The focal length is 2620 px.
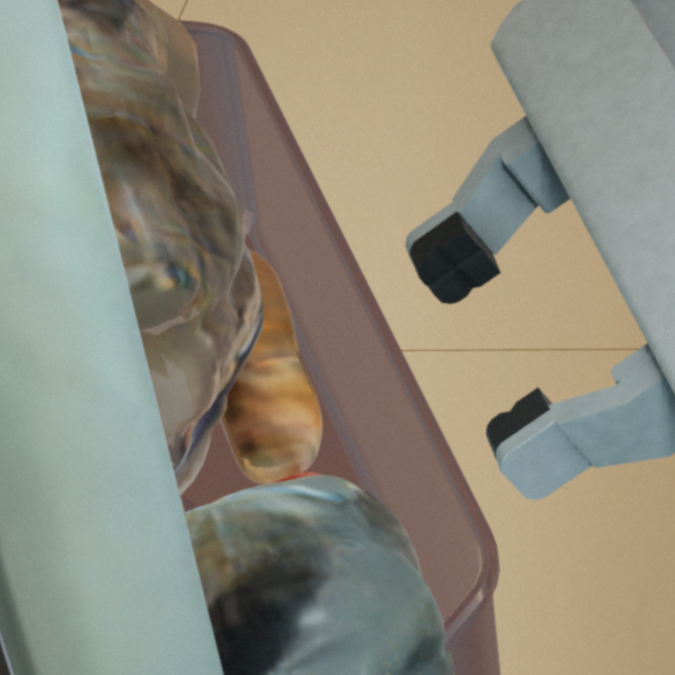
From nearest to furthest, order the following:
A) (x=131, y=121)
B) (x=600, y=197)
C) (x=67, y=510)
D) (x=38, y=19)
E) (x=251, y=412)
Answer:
1. (x=38, y=19)
2. (x=67, y=510)
3. (x=600, y=197)
4. (x=131, y=121)
5. (x=251, y=412)

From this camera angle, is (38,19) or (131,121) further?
(131,121)

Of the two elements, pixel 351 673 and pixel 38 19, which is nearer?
pixel 38 19

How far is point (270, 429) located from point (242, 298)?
57mm

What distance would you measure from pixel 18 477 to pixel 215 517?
0.369 feet

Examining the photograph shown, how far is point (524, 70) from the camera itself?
0.695 meters

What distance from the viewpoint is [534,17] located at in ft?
2.323

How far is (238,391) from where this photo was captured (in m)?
0.885

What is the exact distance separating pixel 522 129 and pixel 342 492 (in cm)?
10.7

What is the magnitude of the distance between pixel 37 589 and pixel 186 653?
0.050 metres

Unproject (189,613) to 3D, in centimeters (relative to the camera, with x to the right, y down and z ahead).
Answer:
(-3.5, 6.5, 61.5)

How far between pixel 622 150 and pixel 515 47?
0.068 meters

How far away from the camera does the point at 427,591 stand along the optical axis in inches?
26.56

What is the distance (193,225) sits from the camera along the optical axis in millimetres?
781

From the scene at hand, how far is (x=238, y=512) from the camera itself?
2.203ft

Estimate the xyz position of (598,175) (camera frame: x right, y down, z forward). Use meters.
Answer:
(0.065, -0.040, 0.646)

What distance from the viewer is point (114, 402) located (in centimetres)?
57.3

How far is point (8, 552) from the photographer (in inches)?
22.71

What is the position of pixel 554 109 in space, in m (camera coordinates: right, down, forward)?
(0.056, -0.059, 0.675)

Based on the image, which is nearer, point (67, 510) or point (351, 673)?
point (67, 510)

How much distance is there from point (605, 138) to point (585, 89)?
23mm

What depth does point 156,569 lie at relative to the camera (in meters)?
0.603

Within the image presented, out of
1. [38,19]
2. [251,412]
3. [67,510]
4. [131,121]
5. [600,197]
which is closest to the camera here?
[38,19]
